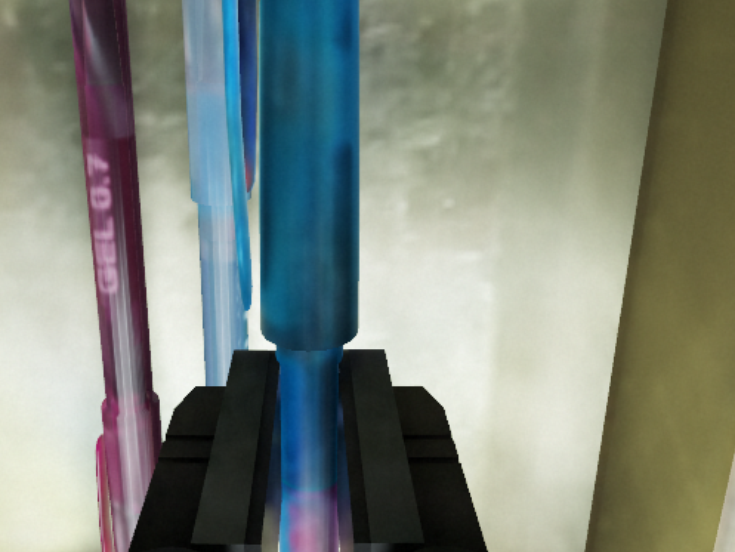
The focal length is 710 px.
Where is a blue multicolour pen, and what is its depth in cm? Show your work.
Location: (292, 203)
Opposite edges: (238, 270), (359, 270)
Size in the image = 359 - 238 = 121 px
Physical size ~ 1.5 cm
Depth = focal length * physical size / size in the image = 710 * 1.5 / 121 = 8.8 cm
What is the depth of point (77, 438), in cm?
16.6
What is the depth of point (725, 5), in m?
0.116
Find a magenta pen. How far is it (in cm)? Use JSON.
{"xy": [110, 204], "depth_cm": 13.6}
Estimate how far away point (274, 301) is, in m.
0.090
